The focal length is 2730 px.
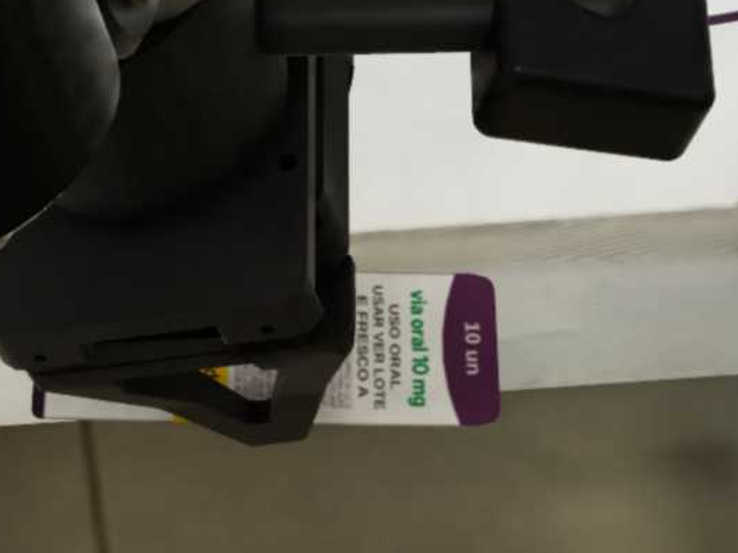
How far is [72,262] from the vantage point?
1.700 feet

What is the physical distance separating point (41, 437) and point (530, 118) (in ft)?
1.069

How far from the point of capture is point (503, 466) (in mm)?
797

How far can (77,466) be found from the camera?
791 mm

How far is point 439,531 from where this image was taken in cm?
78.4

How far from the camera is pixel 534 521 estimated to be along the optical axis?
787mm

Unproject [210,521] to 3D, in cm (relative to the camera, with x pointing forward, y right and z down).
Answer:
(78.2, -4.5, 7.0)

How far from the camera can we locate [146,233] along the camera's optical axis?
51.8 cm

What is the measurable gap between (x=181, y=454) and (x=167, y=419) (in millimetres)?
193

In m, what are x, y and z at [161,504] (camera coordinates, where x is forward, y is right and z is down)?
(0.785, -0.060, 0.066)

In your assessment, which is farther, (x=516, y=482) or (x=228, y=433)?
(x=516, y=482)

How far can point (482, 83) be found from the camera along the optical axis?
507 mm

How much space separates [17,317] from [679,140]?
0.422ft

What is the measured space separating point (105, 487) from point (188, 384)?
0.217 metres

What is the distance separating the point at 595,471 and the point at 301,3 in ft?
1.047

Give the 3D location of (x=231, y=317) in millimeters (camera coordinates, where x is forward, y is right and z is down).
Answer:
(507, -26, 8)

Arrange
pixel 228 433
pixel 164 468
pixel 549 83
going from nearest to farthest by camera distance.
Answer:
pixel 549 83
pixel 228 433
pixel 164 468

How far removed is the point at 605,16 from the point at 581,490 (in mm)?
308

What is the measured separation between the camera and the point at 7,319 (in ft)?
1.689

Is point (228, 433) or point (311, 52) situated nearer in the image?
point (311, 52)

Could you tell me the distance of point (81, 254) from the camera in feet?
1.702

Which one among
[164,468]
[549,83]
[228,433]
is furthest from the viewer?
[164,468]

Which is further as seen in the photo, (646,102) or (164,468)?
(164,468)
